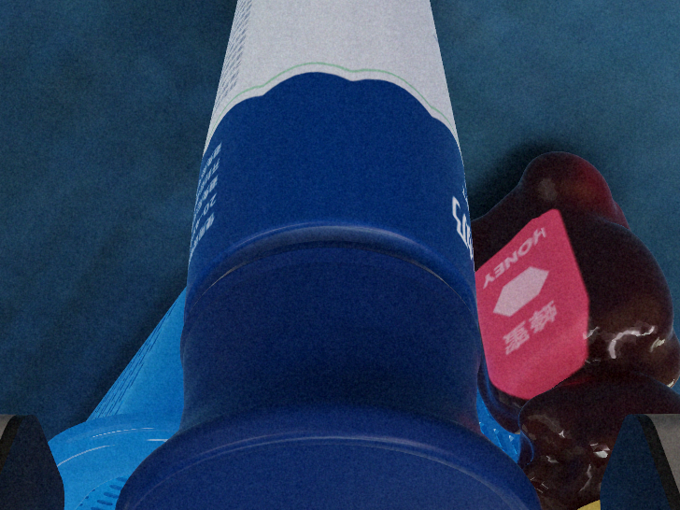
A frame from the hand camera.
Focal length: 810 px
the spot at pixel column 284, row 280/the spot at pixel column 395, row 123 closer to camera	The spot at pixel column 284, row 280.
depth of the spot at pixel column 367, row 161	11.6 centimetres.
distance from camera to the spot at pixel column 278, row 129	12.3 centimetres.
